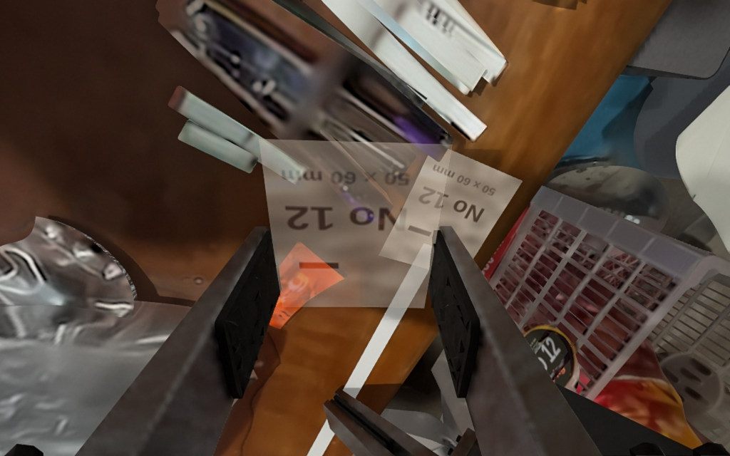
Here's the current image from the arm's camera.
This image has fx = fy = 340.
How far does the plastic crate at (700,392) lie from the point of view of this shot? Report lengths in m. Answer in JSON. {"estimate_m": 0.546}
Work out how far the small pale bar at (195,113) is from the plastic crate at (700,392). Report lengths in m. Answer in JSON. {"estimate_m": 0.791}
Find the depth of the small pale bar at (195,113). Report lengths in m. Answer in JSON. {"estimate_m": 0.128}
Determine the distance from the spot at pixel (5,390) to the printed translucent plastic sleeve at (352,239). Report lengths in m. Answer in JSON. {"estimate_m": 0.139}
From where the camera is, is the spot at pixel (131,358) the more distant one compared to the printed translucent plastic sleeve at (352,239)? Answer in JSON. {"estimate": true}
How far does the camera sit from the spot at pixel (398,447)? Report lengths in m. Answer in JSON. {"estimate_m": 0.180}
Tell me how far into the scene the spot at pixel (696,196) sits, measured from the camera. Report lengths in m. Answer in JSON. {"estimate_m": 0.424}
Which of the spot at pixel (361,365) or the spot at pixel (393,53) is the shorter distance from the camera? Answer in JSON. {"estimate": "spot at pixel (393,53)"}
